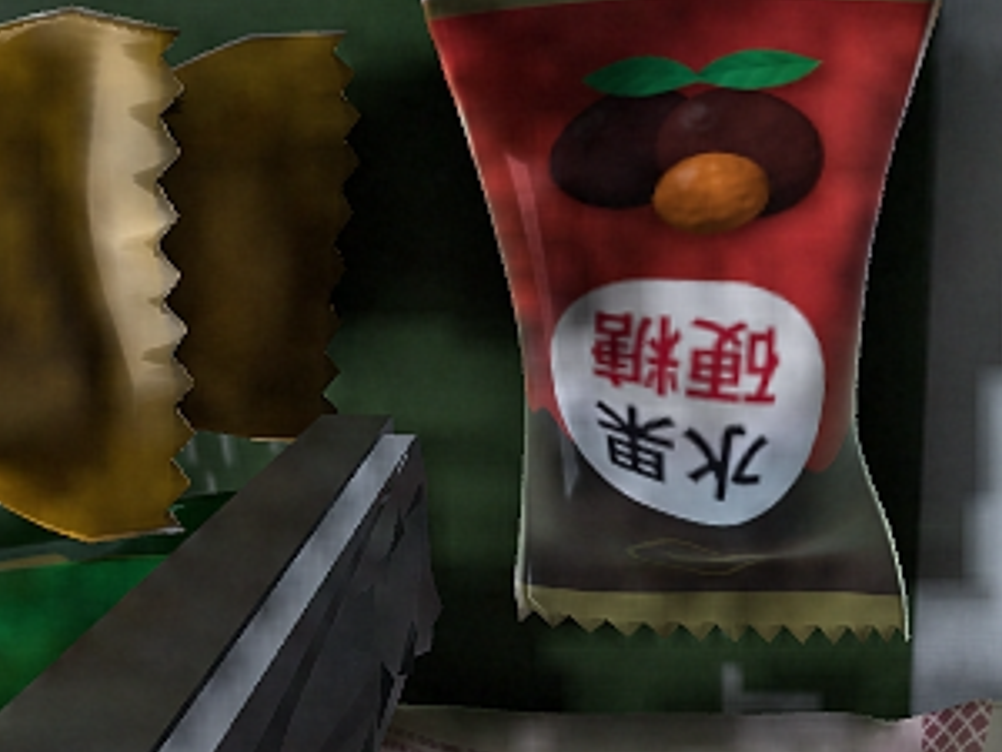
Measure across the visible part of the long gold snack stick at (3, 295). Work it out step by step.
Real size: about 3.4 cm
Endpoints: (3, 23), (3, 503)
Size in pixels = 503 - 23 = 480 px
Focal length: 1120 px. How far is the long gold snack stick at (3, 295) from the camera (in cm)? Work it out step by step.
Distance = focal length * real size / size in pixels = 1120 * 3.4 / 480 = 7.9 cm
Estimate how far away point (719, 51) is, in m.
0.09
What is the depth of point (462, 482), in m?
0.12
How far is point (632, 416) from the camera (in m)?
0.10
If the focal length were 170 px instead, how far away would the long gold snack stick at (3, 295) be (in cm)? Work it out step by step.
Distance = focal length * real size / size in pixels = 170 * 3.4 / 480 = 1.2 cm
